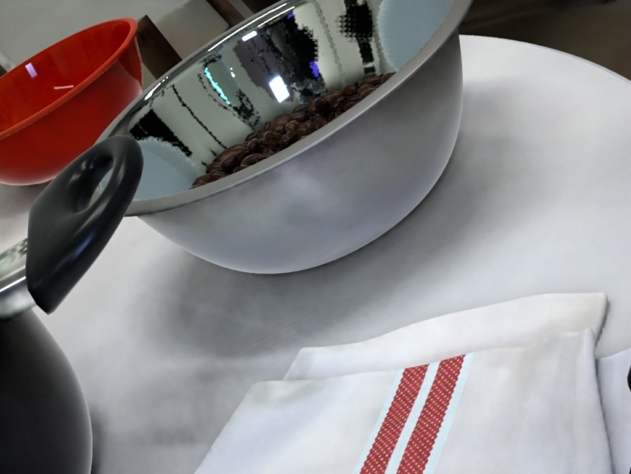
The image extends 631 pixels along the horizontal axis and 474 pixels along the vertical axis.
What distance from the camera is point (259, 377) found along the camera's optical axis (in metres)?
0.493

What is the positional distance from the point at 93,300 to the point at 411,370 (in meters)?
0.264

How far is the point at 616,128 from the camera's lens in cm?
51.5

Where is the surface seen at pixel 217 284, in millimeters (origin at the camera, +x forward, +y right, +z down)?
(581, -47, 23)

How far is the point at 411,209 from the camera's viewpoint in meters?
0.527

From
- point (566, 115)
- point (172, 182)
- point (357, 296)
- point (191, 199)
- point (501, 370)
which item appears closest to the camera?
point (501, 370)

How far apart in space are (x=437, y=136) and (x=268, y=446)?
156mm

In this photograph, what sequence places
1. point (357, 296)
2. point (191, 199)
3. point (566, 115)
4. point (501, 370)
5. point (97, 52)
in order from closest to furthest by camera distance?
point (501, 370) < point (191, 199) < point (357, 296) < point (566, 115) < point (97, 52)

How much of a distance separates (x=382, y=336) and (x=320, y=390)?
0.034 metres

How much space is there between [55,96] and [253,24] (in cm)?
33.4

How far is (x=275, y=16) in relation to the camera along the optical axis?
0.624m

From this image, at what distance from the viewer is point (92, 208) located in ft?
1.362

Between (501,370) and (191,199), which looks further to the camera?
(191,199)

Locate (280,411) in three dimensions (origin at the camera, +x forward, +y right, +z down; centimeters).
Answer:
(43.7, -1.2, 6.2)

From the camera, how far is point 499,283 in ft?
1.519

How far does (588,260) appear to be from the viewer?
17.58 inches

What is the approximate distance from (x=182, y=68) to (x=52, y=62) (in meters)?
0.325

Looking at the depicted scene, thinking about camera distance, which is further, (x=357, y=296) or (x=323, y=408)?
(x=357, y=296)

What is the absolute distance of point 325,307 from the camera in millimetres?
513

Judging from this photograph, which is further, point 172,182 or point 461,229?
point 172,182

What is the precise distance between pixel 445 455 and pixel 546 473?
3.6 cm

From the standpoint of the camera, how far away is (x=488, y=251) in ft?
1.593

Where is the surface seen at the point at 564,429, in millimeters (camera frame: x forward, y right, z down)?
(365, 75, 57)
